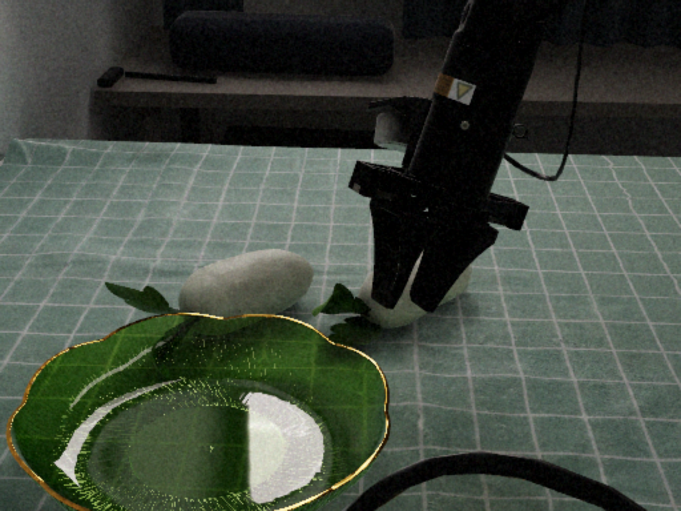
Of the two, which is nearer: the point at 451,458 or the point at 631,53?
the point at 451,458

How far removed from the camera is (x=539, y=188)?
113.5 cm

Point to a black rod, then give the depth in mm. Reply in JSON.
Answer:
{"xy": [129, 73], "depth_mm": 1610}

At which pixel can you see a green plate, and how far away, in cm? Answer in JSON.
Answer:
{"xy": [291, 450], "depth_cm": 68.7}

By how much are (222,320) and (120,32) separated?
108.9 centimetres

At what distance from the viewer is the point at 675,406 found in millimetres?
748

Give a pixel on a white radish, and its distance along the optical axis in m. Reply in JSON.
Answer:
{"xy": [230, 292], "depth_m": 0.809}

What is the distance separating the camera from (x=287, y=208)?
107.2cm

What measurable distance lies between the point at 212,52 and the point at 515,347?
3.130 feet

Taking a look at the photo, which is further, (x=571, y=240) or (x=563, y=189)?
(x=563, y=189)

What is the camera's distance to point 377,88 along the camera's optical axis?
1.587 m

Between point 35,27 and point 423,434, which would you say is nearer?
point 423,434

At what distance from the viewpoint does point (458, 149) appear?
0.669 metres

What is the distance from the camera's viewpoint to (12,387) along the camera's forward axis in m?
0.756

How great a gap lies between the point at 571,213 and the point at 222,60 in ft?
2.448

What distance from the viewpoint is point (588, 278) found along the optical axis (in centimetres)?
93.4

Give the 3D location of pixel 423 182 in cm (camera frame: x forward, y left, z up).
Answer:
(66.6, -5.4, 4.7)

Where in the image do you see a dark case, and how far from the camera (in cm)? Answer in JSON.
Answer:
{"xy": [319, 44], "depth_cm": 160.3}

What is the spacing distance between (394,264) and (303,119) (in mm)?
1402

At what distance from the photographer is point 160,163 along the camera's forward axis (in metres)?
1.186

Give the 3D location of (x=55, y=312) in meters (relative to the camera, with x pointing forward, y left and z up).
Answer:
(0.862, 0.238, -0.047)
